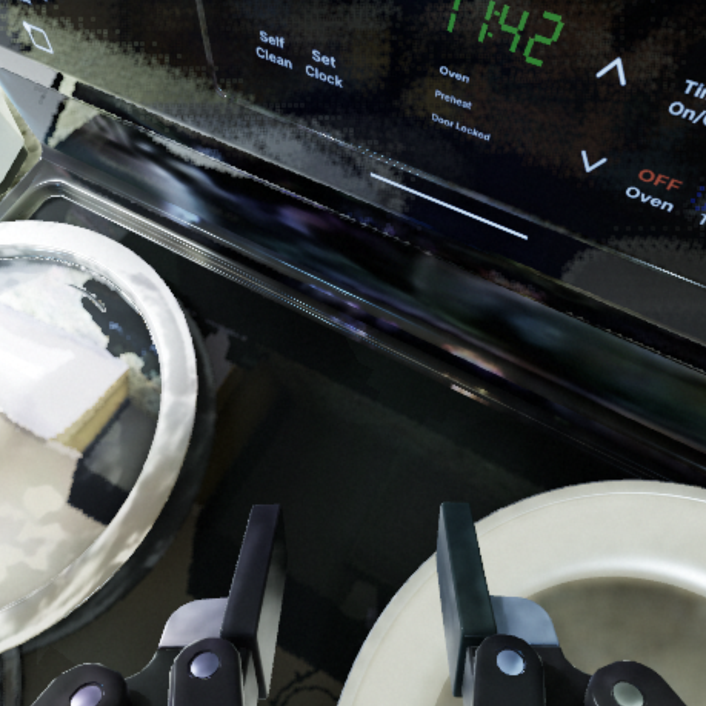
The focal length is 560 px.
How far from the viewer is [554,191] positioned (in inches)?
8.09

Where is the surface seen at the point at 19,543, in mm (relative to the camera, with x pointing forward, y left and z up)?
(350, 206, -120)

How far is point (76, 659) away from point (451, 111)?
1.187 feet

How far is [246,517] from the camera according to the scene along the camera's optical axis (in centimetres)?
36.0

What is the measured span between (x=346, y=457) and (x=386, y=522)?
50mm

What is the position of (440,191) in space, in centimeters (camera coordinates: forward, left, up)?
(23.3, -3.6, 6.5)

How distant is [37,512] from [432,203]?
1.003 ft

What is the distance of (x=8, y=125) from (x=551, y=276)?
21.14 inches

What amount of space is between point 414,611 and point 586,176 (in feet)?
0.71

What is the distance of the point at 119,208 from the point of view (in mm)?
463

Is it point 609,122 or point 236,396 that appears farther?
point 236,396

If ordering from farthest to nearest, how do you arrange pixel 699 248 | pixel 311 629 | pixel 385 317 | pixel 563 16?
1. pixel 385 317
2. pixel 311 629
3. pixel 699 248
4. pixel 563 16

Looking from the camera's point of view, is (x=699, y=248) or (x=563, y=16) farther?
(x=699, y=248)

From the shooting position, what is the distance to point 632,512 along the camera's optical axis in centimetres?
29.2

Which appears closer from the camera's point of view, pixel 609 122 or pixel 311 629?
pixel 609 122

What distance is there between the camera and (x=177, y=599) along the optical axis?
0.34 m

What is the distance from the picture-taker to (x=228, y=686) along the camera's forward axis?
9.1 centimetres

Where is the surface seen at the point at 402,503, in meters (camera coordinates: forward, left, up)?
(0.353, -0.032, -0.097)

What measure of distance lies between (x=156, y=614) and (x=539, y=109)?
33.8 centimetres

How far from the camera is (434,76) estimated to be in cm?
20.1

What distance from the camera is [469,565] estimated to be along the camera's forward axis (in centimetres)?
11.6

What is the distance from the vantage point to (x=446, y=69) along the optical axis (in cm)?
19.7

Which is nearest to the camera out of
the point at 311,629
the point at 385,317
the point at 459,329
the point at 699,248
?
the point at 699,248
